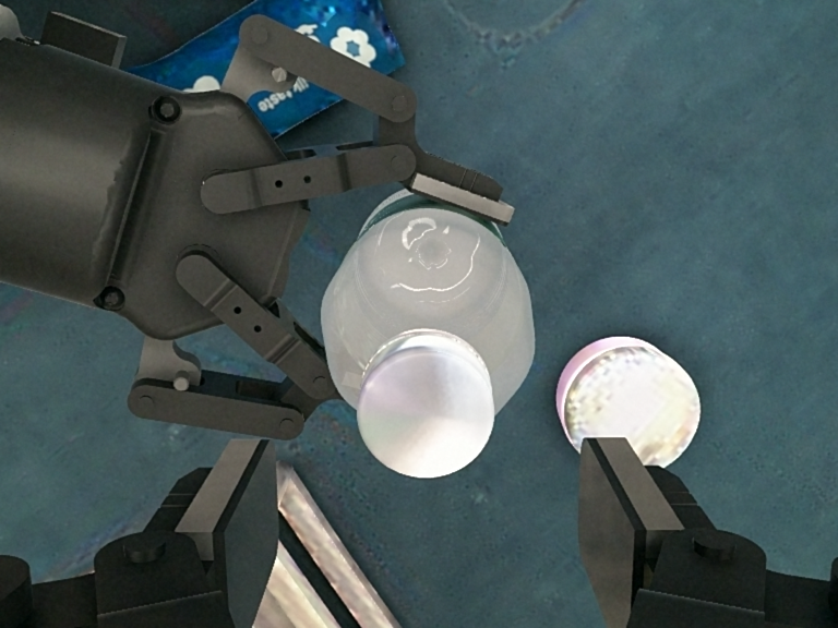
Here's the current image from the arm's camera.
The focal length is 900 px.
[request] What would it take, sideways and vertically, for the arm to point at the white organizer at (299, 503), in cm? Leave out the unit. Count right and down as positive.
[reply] -6.0, +12.2
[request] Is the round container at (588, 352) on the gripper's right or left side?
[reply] right
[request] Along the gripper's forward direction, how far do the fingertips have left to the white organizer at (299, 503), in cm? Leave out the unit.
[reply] 26.0
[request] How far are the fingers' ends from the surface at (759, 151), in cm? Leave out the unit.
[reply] 31.7
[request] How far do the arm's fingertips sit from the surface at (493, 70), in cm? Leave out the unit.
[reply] 28.5
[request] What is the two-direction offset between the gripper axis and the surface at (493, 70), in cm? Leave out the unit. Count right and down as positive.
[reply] +3.1, -8.0
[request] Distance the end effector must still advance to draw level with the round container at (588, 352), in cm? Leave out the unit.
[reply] 26.1
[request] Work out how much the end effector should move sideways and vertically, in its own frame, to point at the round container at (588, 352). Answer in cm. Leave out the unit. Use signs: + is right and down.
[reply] +7.6, +4.7
